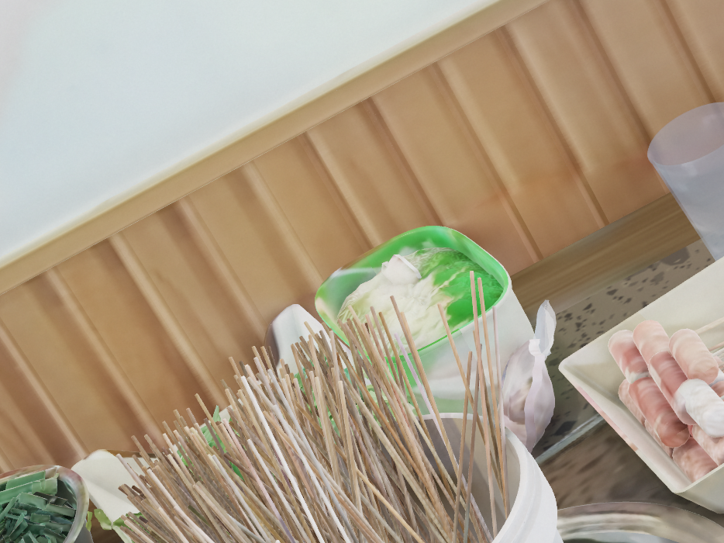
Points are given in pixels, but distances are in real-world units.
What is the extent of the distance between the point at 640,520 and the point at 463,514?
14.4 centimetres

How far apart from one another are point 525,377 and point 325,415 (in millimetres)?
314

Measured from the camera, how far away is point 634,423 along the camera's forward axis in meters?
2.319

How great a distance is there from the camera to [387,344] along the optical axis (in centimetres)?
241.6

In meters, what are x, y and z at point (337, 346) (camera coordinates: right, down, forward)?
(-0.017, 0.052, 2.122)

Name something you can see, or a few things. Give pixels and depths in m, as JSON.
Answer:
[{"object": "skewer", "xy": [498, 377], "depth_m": 2.054}]

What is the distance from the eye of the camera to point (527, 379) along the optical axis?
2.341 metres

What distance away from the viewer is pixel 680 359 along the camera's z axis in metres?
2.216

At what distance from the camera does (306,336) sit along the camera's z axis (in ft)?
8.499

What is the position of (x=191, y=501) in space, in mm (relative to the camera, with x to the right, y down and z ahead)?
(-118, 158, 2091)

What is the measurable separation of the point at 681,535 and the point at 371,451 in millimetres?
250

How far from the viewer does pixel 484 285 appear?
2.428 metres

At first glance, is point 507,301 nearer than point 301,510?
No

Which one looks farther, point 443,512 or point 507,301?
point 507,301

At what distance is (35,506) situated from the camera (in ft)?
8.181

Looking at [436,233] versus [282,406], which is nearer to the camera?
[282,406]

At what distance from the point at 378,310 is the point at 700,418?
383 millimetres

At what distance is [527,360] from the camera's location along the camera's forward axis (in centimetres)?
235.7
